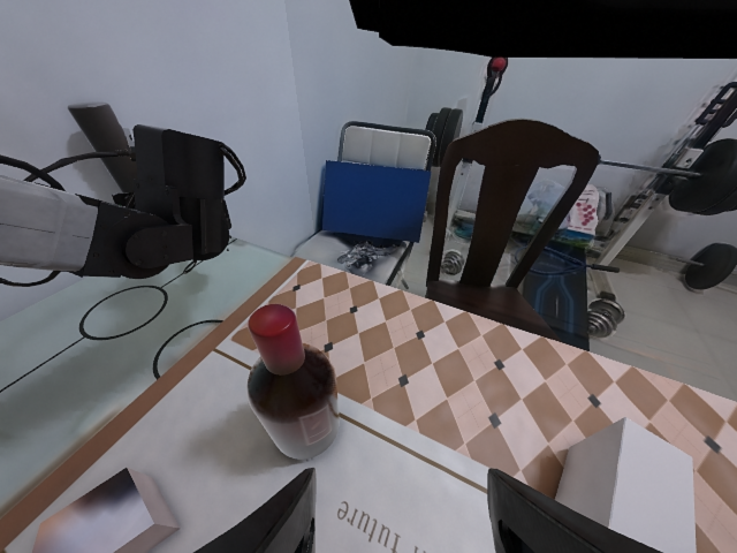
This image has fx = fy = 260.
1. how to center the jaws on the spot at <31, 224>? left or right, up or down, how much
22 centimeters left, 10 centimeters up
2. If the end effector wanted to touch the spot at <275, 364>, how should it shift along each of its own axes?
8 centimeters left, 0 centimeters up, 11 centimeters forward
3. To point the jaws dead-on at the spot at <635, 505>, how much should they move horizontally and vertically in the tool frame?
19 centimeters right, 11 centimeters down
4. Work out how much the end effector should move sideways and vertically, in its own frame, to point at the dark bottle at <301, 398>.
6 centimeters left, 3 centimeters down
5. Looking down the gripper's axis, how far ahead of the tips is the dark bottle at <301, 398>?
13 centimeters
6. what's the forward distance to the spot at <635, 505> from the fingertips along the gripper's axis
11 centimeters
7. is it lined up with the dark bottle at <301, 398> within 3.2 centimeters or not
no
